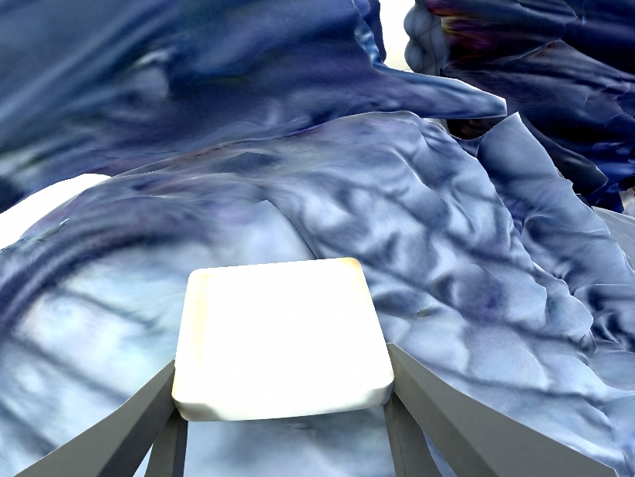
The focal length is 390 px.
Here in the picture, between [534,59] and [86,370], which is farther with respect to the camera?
[534,59]

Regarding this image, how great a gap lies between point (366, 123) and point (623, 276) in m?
0.20

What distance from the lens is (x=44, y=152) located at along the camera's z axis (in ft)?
0.81

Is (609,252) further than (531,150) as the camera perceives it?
No

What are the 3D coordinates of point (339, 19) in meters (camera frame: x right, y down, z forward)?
(0.019, -0.169, 0.271)

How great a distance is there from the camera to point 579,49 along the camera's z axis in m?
0.33

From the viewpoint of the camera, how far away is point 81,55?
186mm

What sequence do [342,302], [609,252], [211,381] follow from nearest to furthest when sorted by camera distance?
1. [211,381]
2. [342,302]
3. [609,252]

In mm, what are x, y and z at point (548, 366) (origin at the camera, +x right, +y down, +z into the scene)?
(117, 62, 166)

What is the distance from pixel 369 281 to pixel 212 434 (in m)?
0.10

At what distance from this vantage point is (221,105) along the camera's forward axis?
0.24 metres

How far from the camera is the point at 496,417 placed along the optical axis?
6.4 centimetres

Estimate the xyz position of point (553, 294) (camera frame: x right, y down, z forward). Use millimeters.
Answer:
(137, 31, 197)

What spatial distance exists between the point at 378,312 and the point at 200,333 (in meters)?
0.10

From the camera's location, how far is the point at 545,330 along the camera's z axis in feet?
0.61

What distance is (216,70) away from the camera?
0.23 meters

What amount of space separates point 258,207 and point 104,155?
176 millimetres

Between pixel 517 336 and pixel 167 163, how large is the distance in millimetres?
242

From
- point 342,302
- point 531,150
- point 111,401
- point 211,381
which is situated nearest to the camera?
point 211,381

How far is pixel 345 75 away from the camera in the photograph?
277 mm

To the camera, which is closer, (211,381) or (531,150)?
(211,381)

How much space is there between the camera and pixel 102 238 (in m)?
0.20
